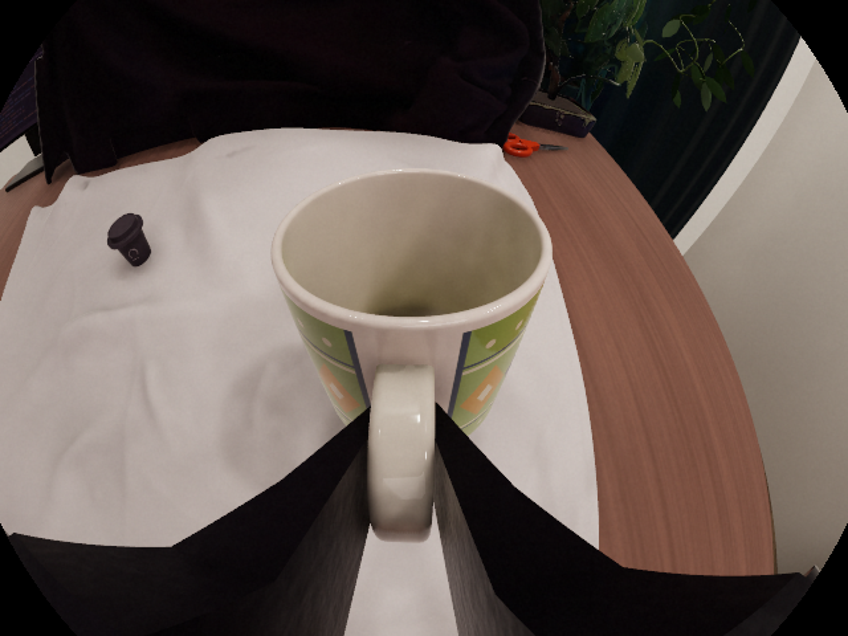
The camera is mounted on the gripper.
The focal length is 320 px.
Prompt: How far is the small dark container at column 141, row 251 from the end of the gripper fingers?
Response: 10 in.

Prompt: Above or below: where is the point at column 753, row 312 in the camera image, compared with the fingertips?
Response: Above.

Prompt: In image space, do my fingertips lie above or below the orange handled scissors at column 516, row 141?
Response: Below.

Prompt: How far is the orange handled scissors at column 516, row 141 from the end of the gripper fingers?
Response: 16 in.

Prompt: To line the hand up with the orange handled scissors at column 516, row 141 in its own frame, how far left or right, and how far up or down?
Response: Right: 5 in; up: 6 in.

